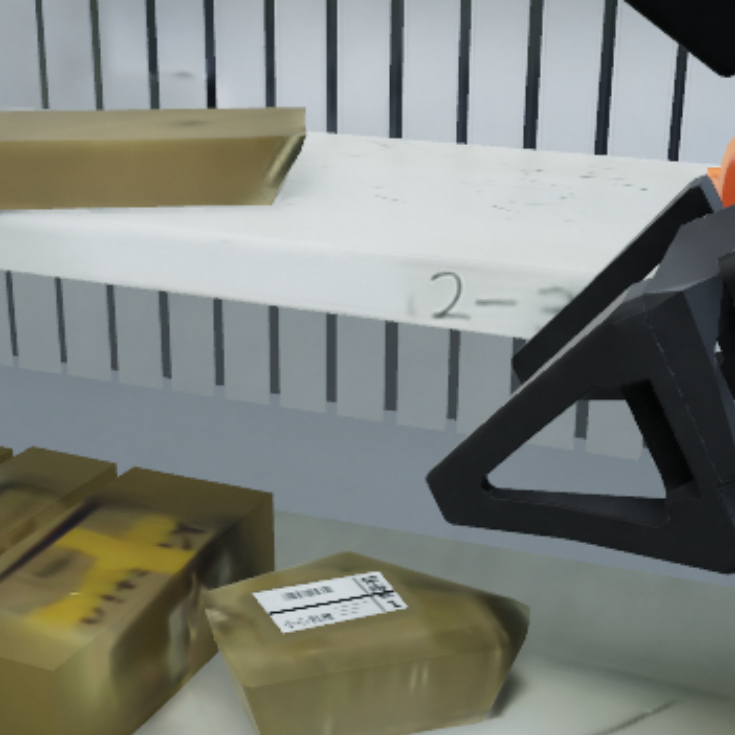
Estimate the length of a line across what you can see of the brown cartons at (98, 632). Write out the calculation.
Physical span ≈ 22.2 cm
Endpoints: (32, 534), (152, 713)
Apparent span = sqrt((152 - 32)^2 + (713 - 534)^2) = 216 px
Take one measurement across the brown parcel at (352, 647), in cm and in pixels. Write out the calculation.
Physical span ≈ 29.2 cm
Endpoints: (227, 670), (529, 616)
Apparent span = sqrt((529 - 227)^2 + (670 - 616)^2) = 307 px
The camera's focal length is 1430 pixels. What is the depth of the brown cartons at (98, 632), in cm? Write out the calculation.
Depth = focal length * physical span / apparent span = 1430 * 22.2 / 216 = 147.0 cm
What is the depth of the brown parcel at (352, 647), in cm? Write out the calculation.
Depth = focal length * physical span / apparent span = 1430 * 29.2 / 307 = 136.0 cm
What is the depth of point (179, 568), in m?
1.378
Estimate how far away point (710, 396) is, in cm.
30.8
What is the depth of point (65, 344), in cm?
173.1
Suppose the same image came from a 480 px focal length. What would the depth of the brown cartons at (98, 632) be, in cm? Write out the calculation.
Depth = focal length * physical span / apparent span = 480 * 22.2 / 216 = 49.3 cm
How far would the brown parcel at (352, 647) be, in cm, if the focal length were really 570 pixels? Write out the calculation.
Depth = focal length * physical span / apparent span = 570 * 29.2 / 307 = 54.2 cm
